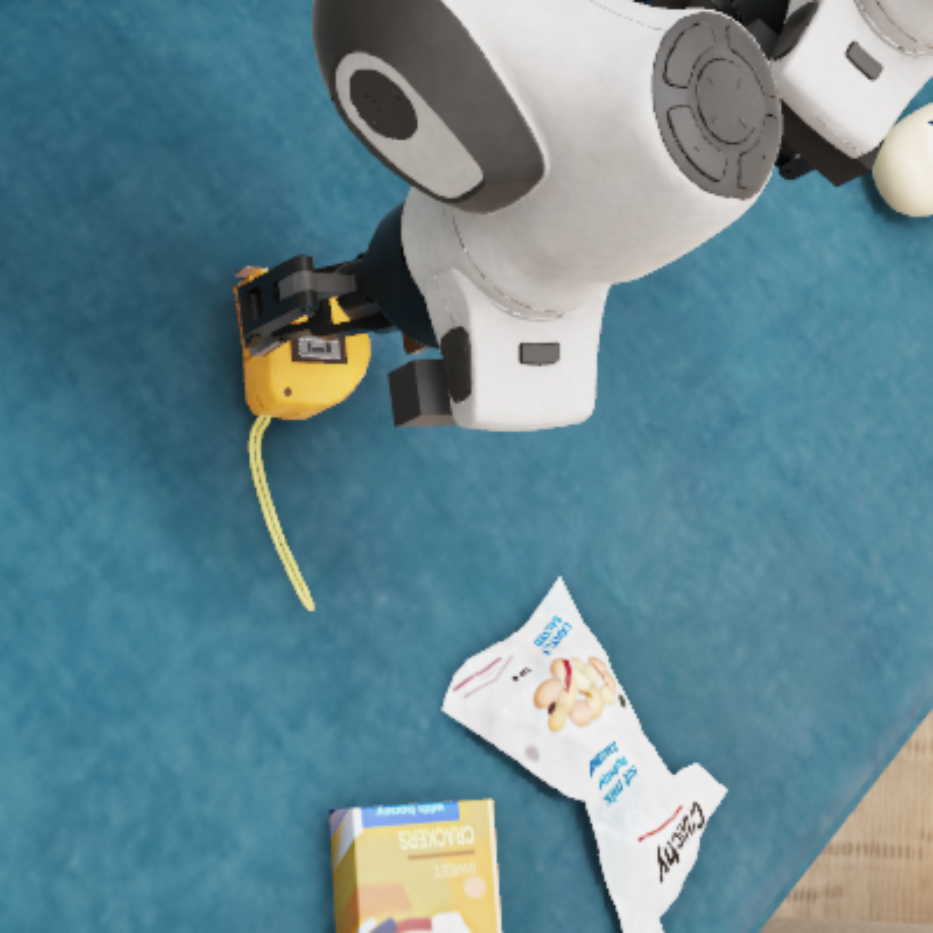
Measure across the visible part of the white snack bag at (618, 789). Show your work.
Physical span ≈ 17.7 cm
Edge pixels: (499, 641), (687, 873)
Span in pixels = √((687 − 499)² + (873 − 641)²) = 299 px
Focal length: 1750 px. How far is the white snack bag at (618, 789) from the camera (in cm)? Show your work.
Distance = focal length × physical span / span in pixels = 1750 × 17.7 / 299 = 103.6 cm
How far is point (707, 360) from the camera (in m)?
1.118
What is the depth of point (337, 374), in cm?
94.5
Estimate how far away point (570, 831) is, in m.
1.004
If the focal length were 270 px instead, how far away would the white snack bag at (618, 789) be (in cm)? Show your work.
Distance = focal length × physical span / span in pixels = 270 × 17.7 / 299 = 16.0 cm
